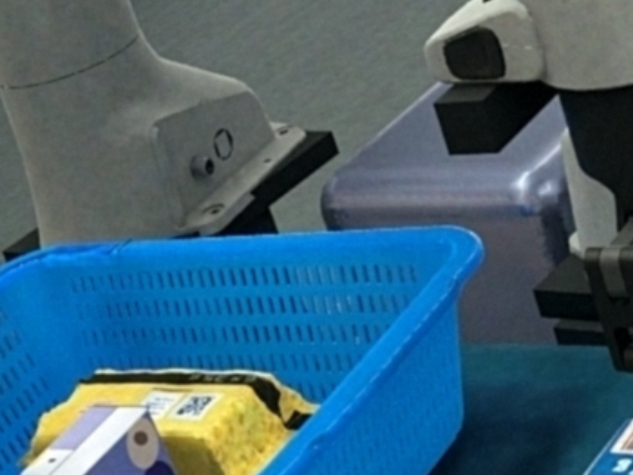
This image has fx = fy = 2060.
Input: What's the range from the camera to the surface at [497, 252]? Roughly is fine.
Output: I'd estimate 1.4 m.
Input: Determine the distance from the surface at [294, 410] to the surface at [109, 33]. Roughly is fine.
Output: The distance is about 0.4 m.
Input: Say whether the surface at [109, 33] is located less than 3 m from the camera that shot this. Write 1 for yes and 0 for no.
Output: 1
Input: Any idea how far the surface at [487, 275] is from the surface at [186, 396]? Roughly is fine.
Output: Estimated: 0.3 m.
